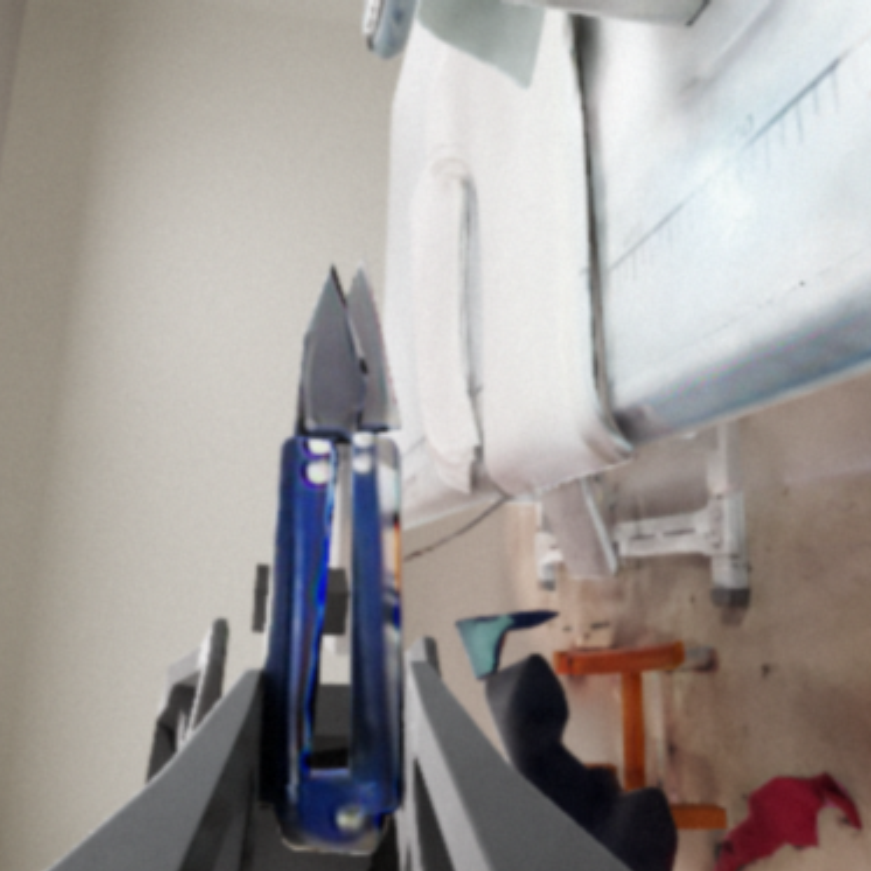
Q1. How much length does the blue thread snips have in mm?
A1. 100 millimeters

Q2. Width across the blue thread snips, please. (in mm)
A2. 23 millimeters

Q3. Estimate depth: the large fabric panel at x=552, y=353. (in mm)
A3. 257 millimeters

